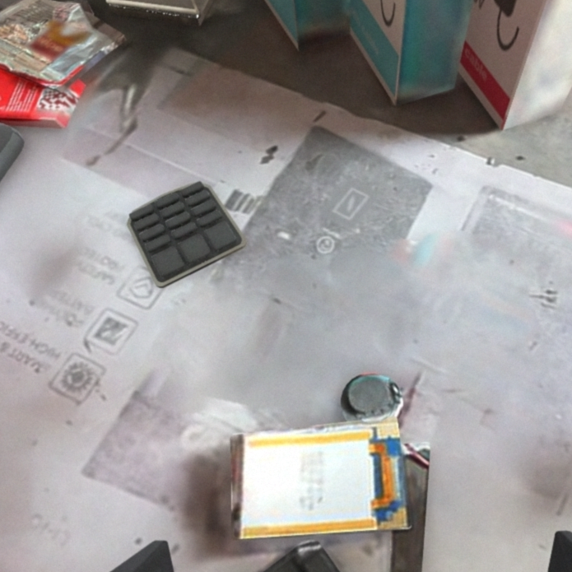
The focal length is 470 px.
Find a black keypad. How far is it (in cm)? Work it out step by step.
Pixel: (188, 211)
Edges: (139, 252), (226, 209)
Apparent size = sqrt((226 - 139)**2 + (252 - 209)**2) = 97 px
Actual size ~ 4.3 cm
Distance from the camera = focal length * actual size / apparent size = 470 * 4.3 / 97 = 20.8 cm
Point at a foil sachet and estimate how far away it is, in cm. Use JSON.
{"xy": [30, 53], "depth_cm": 24.2}
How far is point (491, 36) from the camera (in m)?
0.211
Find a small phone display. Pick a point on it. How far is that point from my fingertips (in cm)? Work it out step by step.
Where the fingertips would meet: at (358, 557), depth ~ 10.9 cm
Small phone display: at (352, 485), depth ~ 16.7 cm
Ahead = object depth - fingertip depth = 16.7 - 10.9 = 5.8 cm
Right of the fingertips ~ 0.0 cm
Down from the fingertips ~ -0.1 cm
Straight-line distance = sqrt(ahead**2 + right**2 + down**2) = sqrt(5.8**2 + 0.0**2 + (-0.1)**2) = 5.8 cm
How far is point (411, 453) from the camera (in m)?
0.173
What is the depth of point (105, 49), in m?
0.247
